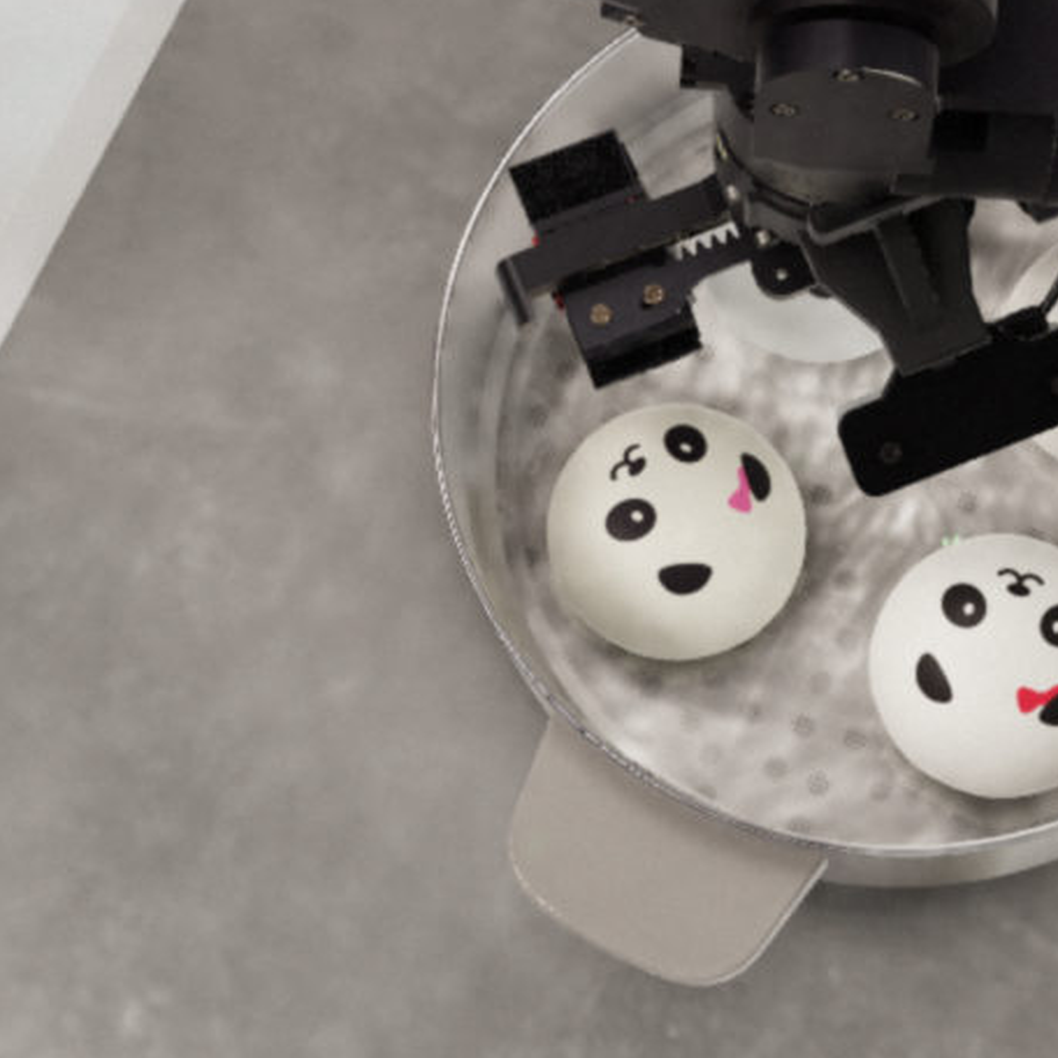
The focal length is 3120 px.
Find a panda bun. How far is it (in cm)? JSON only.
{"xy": [650, 527], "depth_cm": 81.5}
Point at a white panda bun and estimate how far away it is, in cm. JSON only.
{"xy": [1010, 687], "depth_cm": 79.8}
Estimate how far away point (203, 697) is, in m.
0.861
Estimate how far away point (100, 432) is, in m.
0.880
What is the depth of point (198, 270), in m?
0.890
